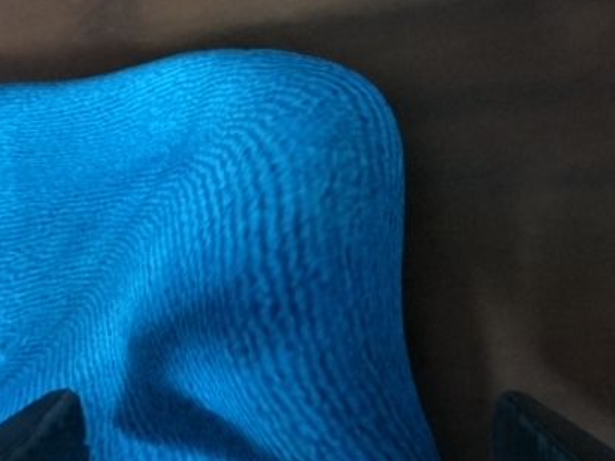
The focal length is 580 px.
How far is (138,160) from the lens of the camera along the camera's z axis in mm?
145

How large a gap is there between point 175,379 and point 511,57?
0.089 meters

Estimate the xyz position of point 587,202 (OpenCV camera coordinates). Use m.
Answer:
(0.051, -0.005, 0.109)

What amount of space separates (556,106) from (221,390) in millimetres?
81

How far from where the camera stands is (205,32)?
15.2 centimetres

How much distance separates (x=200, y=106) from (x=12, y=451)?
0.263ft

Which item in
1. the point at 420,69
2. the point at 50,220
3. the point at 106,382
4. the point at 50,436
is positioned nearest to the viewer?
the point at 50,436

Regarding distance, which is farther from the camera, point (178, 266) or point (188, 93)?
point (188, 93)

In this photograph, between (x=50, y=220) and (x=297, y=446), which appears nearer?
(x=297, y=446)

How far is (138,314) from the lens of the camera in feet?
0.312

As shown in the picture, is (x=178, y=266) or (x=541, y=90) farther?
(x=541, y=90)

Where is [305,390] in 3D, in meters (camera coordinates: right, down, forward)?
(0.000, 0.023, 0.084)

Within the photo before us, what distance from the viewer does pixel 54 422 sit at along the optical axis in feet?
0.255

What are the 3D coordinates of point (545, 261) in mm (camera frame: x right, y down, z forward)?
(45, 6, 112)

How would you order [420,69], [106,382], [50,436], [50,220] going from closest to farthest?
[50,436] → [106,382] → [420,69] → [50,220]

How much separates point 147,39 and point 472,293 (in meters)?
0.112

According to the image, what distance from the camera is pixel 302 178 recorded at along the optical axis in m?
0.076

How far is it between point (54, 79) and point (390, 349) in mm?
141

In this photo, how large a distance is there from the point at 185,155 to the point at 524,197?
7.1cm

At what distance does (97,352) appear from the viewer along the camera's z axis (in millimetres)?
107

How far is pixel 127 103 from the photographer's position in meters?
0.138

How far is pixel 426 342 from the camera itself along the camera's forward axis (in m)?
0.120

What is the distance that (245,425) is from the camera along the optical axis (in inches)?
3.51
